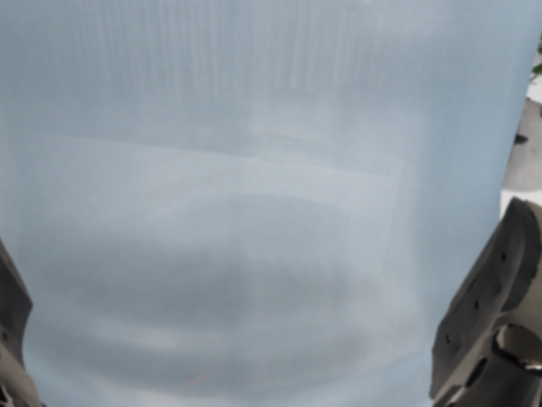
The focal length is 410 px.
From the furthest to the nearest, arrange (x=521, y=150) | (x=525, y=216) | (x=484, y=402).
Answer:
(x=521, y=150)
(x=525, y=216)
(x=484, y=402)

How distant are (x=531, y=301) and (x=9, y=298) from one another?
11.5 centimetres

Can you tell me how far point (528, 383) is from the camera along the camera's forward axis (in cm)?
6.4

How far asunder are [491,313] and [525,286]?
0.017 meters

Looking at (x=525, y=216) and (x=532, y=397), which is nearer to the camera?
(x=532, y=397)

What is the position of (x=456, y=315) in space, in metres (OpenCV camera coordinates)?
(0.051, 0.031, 0.112)

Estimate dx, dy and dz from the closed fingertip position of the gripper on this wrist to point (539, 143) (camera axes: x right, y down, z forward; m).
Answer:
(0.304, -0.065, 0.321)

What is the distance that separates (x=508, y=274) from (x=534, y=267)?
0.011 metres

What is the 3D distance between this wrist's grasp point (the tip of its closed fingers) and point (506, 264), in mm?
73

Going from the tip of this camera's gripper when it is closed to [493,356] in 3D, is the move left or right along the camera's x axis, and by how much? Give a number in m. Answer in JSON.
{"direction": "right", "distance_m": 0.045}

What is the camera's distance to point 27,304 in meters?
0.109

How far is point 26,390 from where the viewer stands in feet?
0.283

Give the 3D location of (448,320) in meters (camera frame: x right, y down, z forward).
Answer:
(0.050, 0.033, 0.117)

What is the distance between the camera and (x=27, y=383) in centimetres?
9.0

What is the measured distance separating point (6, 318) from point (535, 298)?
115 millimetres

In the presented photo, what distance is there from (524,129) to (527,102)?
29 mm

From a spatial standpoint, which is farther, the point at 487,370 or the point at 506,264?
the point at 506,264

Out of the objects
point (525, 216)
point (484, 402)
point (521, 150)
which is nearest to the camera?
point (484, 402)

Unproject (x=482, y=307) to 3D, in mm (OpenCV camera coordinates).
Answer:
(51, 25, 98)

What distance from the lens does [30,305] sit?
11.1cm

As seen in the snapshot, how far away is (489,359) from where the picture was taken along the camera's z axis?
0.068 metres

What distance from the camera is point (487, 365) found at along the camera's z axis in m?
0.067

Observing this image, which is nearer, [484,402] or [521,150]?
[484,402]

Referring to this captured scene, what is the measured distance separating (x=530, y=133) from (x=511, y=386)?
0.463 m

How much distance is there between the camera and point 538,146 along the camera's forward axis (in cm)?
45.0

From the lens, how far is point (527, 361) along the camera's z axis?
0.218ft

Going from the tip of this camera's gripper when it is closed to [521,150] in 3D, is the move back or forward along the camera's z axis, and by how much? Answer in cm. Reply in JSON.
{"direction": "forward", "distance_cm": 31.6}
